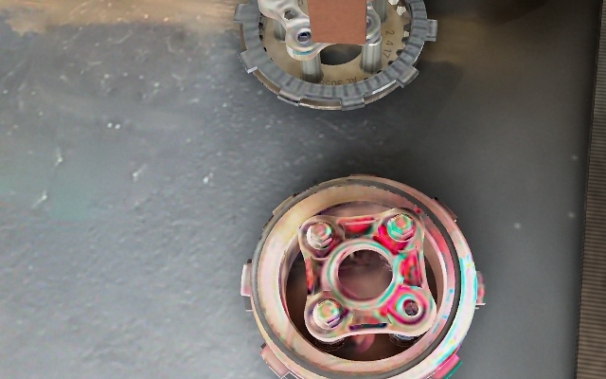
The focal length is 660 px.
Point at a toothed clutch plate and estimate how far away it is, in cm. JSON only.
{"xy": [319, 104], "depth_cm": 37.5}
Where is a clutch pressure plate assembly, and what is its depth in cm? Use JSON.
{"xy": [322, 275], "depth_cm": 29.8}
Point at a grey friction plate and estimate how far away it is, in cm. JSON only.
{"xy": [419, 29], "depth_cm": 38.7}
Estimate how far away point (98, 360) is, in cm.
33.7
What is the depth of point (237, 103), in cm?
39.4
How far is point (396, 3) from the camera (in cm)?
41.1
